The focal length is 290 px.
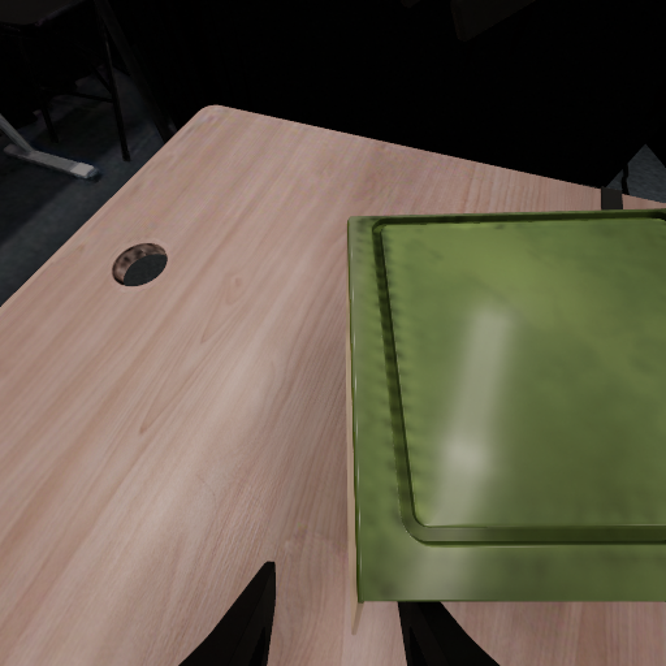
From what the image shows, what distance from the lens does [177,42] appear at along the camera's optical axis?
1227 millimetres

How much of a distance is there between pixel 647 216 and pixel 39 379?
37.9 cm

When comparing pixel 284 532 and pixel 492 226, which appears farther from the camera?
pixel 284 532

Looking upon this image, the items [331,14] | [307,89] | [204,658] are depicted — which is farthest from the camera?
[307,89]

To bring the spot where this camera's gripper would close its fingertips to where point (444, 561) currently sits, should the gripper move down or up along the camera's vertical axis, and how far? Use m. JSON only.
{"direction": "up", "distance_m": 0.025}

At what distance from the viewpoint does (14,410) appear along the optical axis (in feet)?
0.707

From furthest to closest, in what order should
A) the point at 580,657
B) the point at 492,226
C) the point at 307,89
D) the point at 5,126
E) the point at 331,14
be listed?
the point at 5,126
the point at 307,89
the point at 331,14
the point at 580,657
the point at 492,226

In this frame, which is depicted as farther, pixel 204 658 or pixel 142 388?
pixel 142 388

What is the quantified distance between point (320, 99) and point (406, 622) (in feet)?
4.730

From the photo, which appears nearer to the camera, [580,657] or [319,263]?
[580,657]

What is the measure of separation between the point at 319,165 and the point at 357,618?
14.22 inches

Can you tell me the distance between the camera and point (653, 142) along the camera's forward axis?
124.2 cm

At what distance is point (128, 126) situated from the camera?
1.411 meters

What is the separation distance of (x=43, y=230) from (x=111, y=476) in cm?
143.8

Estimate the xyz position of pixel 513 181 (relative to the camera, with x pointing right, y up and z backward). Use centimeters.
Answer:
(19.0, 16.0, -30.7)

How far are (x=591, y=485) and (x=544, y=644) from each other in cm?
15.6

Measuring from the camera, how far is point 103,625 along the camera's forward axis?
0.534 feet

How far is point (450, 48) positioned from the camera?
880mm

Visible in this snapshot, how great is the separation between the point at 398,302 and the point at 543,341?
0.047 m

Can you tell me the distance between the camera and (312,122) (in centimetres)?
120.7

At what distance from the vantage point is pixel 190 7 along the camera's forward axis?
1.091 metres

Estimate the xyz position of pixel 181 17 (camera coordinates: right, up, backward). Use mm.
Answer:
(-597, 1243, -1148)

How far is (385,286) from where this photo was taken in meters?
0.107

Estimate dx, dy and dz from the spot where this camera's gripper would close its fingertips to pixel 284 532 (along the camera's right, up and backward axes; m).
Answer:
(-0.031, -0.044, -0.085)

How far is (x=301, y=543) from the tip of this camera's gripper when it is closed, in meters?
0.098

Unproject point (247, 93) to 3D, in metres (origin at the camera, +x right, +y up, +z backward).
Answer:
(-0.365, 1.028, -1.248)

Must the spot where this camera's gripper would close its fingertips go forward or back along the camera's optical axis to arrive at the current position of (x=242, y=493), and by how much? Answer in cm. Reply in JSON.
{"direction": "forward", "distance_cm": 9.5}
